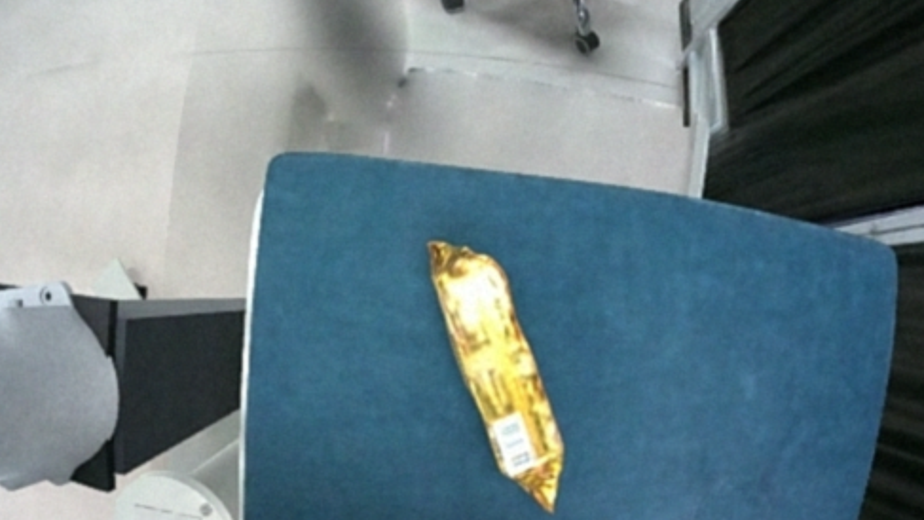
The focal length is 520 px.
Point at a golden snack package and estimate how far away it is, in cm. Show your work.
Location: (477, 352)
Opposite edges: (467, 386), (534, 363)
Span in pixels = √((534 − 467)² + (386 − 363)²) = 71 px
Real span ≈ 4.5 cm
Depth = focal length × real span / span in pixels = 520 × 4.5 / 71 = 33.0 cm
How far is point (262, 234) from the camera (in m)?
0.384
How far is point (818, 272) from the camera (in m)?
0.376
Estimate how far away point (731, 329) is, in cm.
38.0
